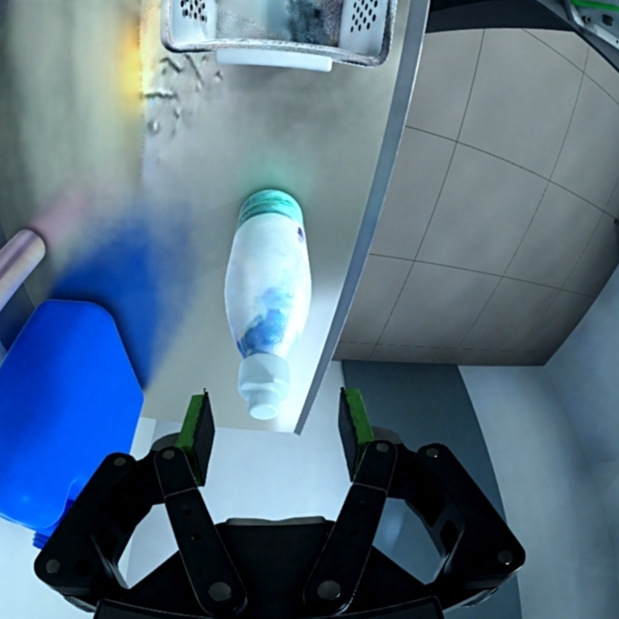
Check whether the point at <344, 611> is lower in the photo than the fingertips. Yes.
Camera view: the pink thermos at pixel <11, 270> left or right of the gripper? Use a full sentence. To bring the tool in line with the pink thermos at pixel <11, 270>, nudge it left.
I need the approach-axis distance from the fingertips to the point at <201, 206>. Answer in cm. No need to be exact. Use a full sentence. The axial distance from the jaws to the point at <201, 206> is 27 cm.
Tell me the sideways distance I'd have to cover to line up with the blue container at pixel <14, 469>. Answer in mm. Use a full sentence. Centering the tool tip on the blue container at pixel <14, 469> calls for a sideways translation of 302 mm to the left.
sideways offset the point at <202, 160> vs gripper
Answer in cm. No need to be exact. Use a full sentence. Seen from the wrist camera, the point at <202, 160> is offset from the fingertips by 8 cm to the left.
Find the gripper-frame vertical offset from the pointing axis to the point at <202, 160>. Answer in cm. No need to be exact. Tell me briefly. It's 14 cm up in the gripper's frame.
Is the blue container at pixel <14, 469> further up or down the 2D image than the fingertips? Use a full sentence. The blue container at pixel <14, 469> is further down in the 2D image.
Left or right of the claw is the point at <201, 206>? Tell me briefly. The point at <201, 206> lies to the gripper's left.
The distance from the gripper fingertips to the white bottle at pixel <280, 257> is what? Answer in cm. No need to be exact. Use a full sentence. The white bottle at pixel <280, 257> is located 13 cm from the end effector's fingertips.
